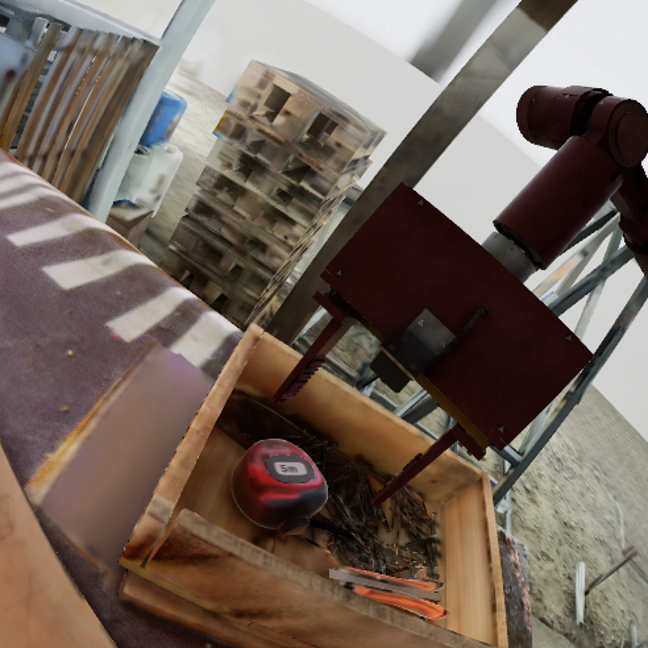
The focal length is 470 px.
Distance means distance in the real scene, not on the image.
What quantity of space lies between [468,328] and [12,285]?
1.503ft

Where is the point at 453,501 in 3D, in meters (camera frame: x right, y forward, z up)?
(0.154, 0.506, -0.206)

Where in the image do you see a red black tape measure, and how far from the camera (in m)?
(279, 485), 0.346 m

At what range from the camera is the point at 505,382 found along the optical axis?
261mm

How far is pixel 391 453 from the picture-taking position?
0.48 meters

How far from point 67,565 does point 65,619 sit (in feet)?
0.17

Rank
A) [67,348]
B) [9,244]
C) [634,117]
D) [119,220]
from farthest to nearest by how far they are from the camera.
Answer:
[119,220] > [9,244] > [67,348] > [634,117]

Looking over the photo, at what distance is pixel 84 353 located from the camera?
428 mm

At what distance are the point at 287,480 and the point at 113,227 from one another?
5.660 feet

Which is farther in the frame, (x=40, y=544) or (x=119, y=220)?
(x=119, y=220)

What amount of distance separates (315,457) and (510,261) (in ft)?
0.92

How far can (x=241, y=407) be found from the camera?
0.45 m

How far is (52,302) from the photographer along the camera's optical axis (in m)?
0.45

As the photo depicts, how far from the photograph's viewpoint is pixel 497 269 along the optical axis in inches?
10.48

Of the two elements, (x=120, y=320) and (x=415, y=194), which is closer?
(x=415, y=194)

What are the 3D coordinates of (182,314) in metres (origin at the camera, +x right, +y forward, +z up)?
(-0.177, 0.567, 0.015)

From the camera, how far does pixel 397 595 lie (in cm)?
35.3

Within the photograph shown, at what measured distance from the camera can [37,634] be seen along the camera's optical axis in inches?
8.00
